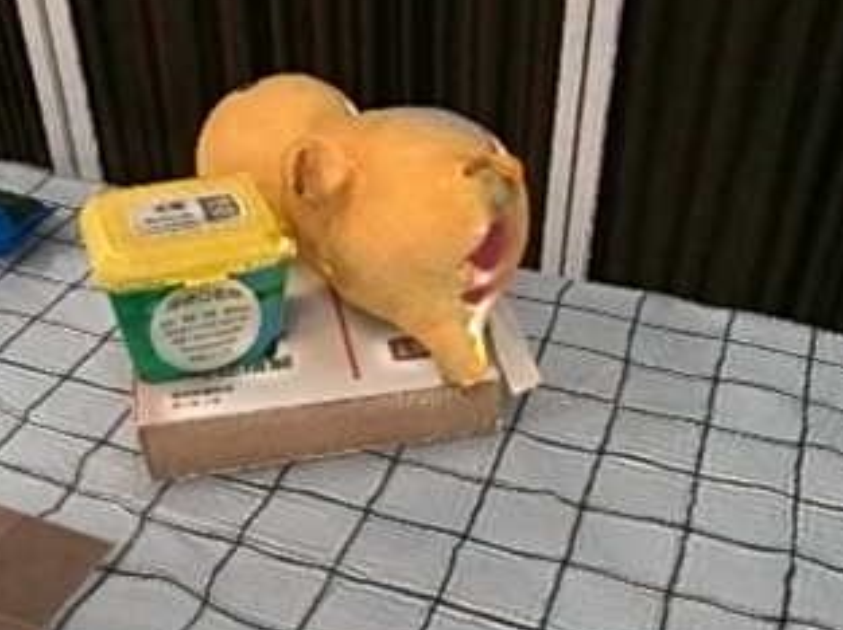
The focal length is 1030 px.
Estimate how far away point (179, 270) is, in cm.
45.1
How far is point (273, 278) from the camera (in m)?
0.48
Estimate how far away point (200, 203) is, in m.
0.48
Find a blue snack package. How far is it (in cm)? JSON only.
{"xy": [1, 219], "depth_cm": 63.0}
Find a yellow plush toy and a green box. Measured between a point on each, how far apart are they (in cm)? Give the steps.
Yellow plush toy: pixel (429, 270), depth ≈ 46.7 cm
Green box: pixel (179, 313), depth ≈ 46.8 cm
Difference across the image ≈ 11.5 cm
Depth difference = 46.8 − 46.7 = 0.1 cm
Distance = √(difference across the image² + depth difference²) = √(11.5² + 0.1²) = 11.5 cm
